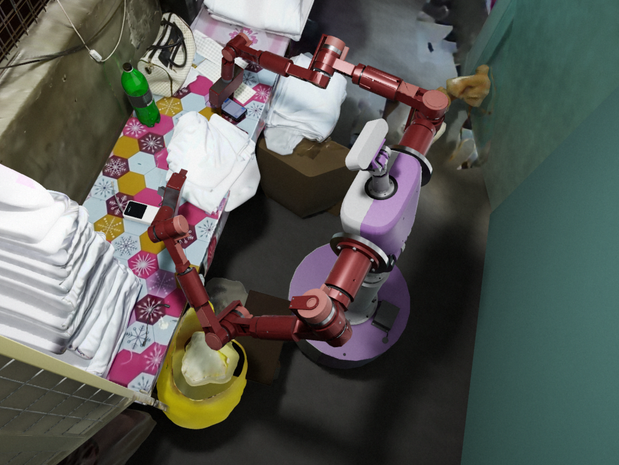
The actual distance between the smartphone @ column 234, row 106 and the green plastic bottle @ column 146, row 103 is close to 0.35 m.
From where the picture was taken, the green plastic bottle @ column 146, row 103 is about 1.78 m away.
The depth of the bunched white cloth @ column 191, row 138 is 1.78 m.
